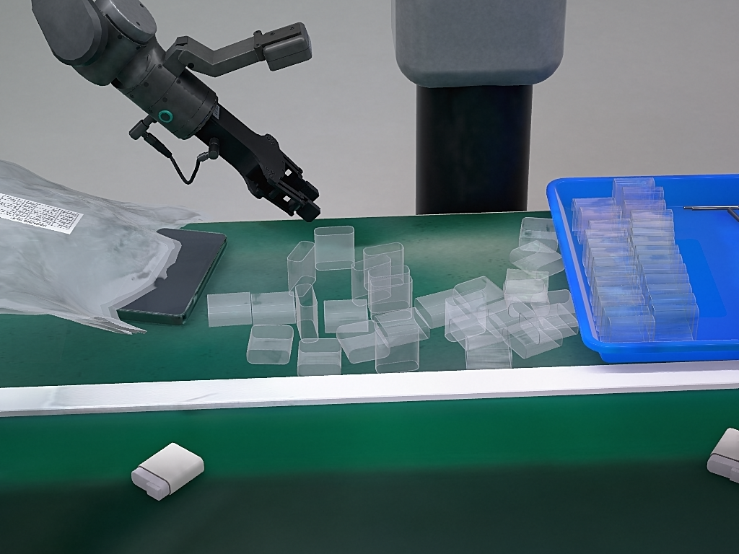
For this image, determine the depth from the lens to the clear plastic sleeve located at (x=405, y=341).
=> 1.53 meters
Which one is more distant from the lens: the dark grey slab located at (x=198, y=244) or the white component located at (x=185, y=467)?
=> the dark grey slab
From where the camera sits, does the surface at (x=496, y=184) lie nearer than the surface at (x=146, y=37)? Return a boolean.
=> false
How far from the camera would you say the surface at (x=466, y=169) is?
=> 1.80 meters
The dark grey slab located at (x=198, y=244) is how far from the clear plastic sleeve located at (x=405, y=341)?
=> 0.31 meters
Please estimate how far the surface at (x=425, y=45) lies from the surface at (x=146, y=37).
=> 0.33 meters
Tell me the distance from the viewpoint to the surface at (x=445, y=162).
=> 1.81 meters
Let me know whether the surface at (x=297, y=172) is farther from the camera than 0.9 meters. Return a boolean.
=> true
